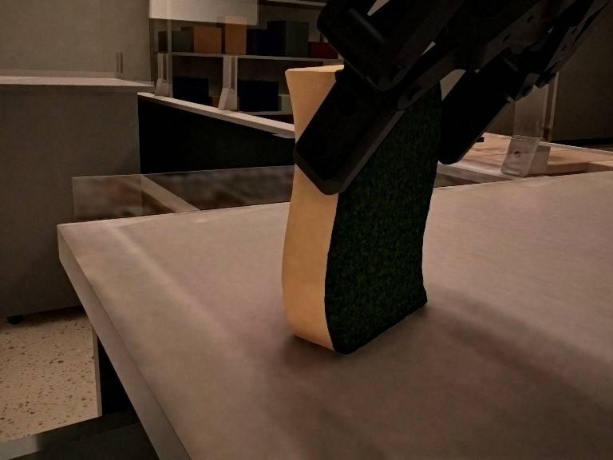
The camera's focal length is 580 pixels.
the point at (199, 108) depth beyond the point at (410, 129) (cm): 172.3
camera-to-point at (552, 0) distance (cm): 16.2
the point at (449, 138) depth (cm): 25.6
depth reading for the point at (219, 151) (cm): 191.2
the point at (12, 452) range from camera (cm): 35.4
